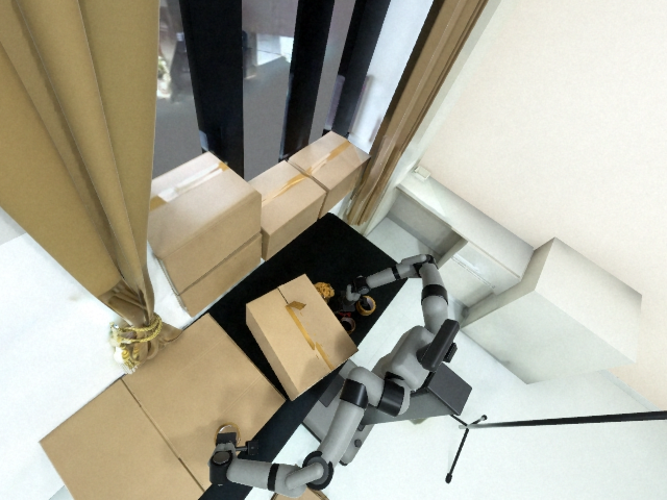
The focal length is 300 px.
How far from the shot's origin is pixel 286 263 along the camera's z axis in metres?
1.67

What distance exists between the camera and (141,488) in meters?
1.03

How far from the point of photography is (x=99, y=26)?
1.228ft

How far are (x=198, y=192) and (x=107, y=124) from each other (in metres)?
0.59

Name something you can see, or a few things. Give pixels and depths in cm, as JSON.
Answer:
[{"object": "closed cardboard box", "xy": [204, 224], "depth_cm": 98.4}, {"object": "brown cardboard box", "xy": [299, 360], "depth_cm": 116.8}, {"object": "taped cardboard box", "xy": [342, 175], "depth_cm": 163.8}]

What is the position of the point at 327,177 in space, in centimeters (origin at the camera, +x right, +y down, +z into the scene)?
(-3.7, -38.7, 159.8)

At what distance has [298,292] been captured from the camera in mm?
1316

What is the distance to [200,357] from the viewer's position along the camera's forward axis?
1.30 m

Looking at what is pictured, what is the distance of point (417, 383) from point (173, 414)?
3.127 ft

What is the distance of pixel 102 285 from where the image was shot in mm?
700

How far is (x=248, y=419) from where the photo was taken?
3.999ft

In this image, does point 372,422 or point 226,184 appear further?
point 372,422

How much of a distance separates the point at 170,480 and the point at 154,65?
4.293ft

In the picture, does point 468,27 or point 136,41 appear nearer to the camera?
point 136,41

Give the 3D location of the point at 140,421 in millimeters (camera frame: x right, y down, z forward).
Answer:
(-749, 660, 1125)

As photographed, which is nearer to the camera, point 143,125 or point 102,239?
point 143,125

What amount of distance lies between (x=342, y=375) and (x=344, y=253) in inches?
30.99

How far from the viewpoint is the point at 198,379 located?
1249mm
